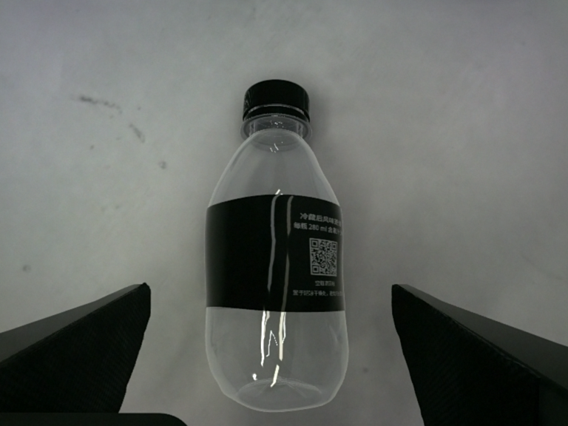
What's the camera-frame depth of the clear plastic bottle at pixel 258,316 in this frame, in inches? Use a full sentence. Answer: The estimated depth of the clear plastic bottle at pixel 258,316 from the camera is 4.9 inches.
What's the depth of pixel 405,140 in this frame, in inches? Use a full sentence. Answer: The estimated depth of pixel 405,140 from the camera is 7.7 inches.
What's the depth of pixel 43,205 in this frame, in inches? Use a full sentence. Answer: The estimated depth of pixel 43,205 from the camera is 7.7 inches.
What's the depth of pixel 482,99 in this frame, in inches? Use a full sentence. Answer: The estimated depth of pixel 482,99 from the camera is 7.7 inches.
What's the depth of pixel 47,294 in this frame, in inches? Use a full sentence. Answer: The estimated depth of pixel 47,294 from the camera is 7.7 inches.
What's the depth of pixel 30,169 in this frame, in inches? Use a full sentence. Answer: The estimated depth of pixel 30,169 from the camera is 7.7 inches.
